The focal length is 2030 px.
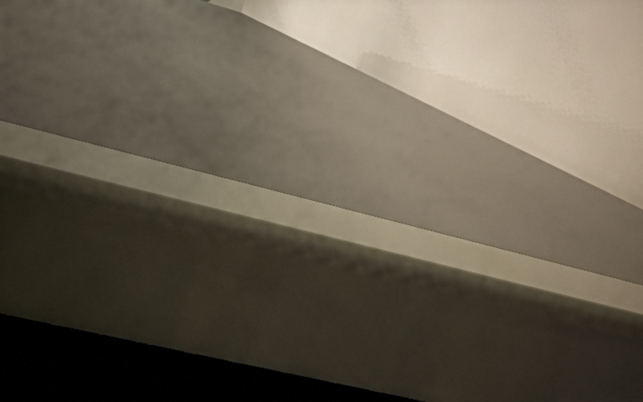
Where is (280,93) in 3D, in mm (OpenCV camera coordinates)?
(-9, -25, 475)

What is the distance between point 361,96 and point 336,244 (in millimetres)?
256

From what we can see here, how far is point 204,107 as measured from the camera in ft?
1.300

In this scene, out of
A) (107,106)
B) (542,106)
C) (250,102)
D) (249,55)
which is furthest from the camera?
(542,106)

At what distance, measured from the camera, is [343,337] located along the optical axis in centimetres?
28.8

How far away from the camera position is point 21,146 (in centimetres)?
27.3

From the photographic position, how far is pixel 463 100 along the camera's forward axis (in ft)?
2.045

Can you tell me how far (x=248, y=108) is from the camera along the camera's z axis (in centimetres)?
42.0

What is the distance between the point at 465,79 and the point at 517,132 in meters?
0.038

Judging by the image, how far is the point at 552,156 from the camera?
0.576 m

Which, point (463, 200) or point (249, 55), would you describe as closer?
point (463, 200)

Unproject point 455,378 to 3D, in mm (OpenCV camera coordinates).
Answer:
(20, 26, 298)

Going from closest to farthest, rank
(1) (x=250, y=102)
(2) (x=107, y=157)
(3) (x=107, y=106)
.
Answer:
(2) (x=107, y=157) → (3) (x=107, y=106) → (1) (x=250, y=102)

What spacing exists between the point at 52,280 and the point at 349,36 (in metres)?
0.436

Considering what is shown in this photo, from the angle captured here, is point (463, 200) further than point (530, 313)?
Yes

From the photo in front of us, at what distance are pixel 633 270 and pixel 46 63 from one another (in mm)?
116

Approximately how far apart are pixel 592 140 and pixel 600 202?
0.090 meters

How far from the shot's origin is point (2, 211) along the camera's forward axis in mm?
261

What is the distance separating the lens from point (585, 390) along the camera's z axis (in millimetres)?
308

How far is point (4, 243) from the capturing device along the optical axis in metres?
0.262

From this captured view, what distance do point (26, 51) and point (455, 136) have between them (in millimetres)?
155

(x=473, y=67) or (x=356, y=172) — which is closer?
(x=356, y=172)

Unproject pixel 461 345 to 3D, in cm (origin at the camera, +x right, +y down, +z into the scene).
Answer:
(2.0, 2.1, 29.6)
